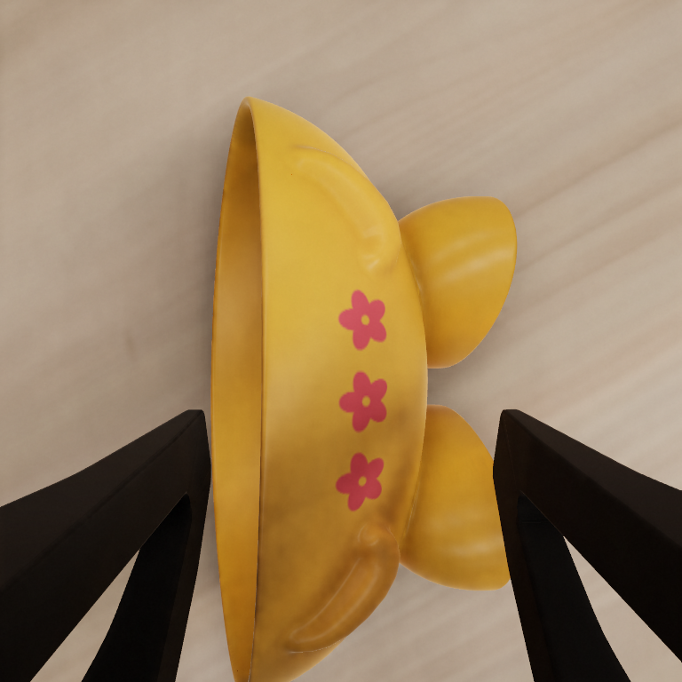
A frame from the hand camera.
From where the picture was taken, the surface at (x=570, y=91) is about 18.1 centimeters away.
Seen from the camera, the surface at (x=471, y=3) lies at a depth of 18.2 centimeters.
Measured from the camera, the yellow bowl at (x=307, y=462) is 10.7 centimeters away.
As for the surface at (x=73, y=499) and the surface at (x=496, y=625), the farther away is the surface at (x=496, y=625).
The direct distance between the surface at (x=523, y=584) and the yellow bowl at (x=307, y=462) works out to 3.9 centimeters.
